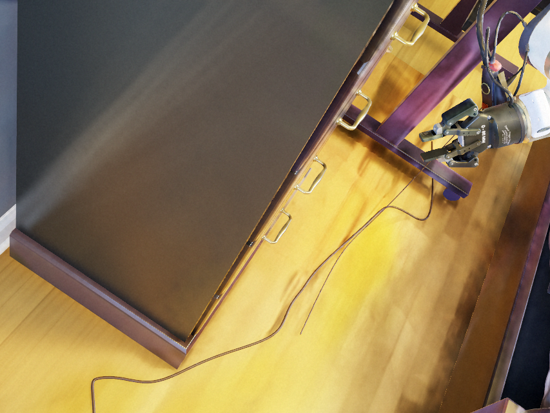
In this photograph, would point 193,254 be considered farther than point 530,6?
No

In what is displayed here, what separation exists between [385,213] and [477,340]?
1.920 ft

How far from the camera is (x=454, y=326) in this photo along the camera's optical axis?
174.5 cm

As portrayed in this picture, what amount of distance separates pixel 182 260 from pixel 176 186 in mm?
193

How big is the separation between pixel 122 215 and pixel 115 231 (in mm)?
64

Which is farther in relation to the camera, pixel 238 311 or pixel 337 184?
pixel 337 184

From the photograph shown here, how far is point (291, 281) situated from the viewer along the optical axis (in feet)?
5.40

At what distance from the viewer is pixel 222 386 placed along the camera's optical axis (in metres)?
1.43

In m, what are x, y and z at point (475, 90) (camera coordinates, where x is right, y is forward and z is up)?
(0.763, 2.377, 0.441)

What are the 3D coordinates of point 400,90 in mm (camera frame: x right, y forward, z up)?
(448, 2225, 413)

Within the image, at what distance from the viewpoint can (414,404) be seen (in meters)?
1.57

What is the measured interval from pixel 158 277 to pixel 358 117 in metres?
0.48

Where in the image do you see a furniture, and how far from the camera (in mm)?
(391, 24), 643 mm

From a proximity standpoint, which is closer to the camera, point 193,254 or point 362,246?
point 193,254

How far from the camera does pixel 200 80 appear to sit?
80.1 centimetres

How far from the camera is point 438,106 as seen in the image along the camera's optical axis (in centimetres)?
225.0

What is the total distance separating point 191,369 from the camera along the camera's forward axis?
1.43 m

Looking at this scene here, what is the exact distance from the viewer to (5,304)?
1.36m
